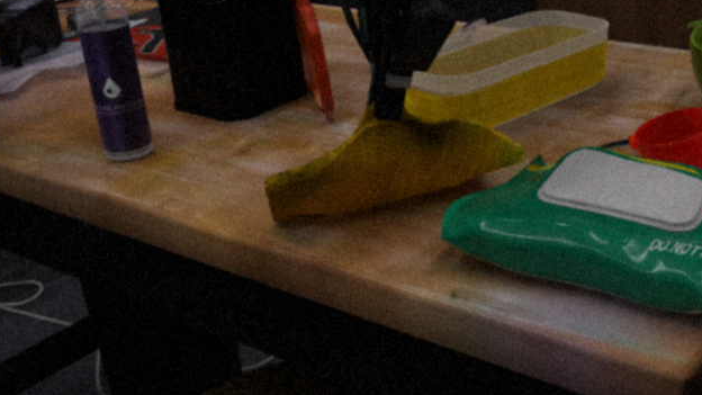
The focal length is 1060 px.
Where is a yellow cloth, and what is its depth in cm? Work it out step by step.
Position in the image: (315, 190)
Endpoints: (265, 180), (487, 126)
Size in pixels = sqrt((487 - 265)^2 + (180 - 126)^2) = 228 px
Physical size ≈ 17.6 cm
Distance = focal length * physical size / size in pixels = 1060 * 17.6 / 228 = 81.8 cm
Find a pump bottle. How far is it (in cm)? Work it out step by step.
Position in the image: (101, 57)
Endpoints: (98, 0), (129, 159)
Size in pixels = sqrt((129 - 98)^2 + (159 - 0)^2) = 162 px
Physical size ≈ 15.5 cm
Distance = focal length * physical size / size in pixels = 1060 * 15.5 / 162 = 101.4 cm
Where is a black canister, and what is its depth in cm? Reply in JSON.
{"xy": [237, 75], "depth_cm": 108.9}
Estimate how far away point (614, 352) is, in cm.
65.6
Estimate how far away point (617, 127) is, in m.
1.012
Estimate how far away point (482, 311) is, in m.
0.713
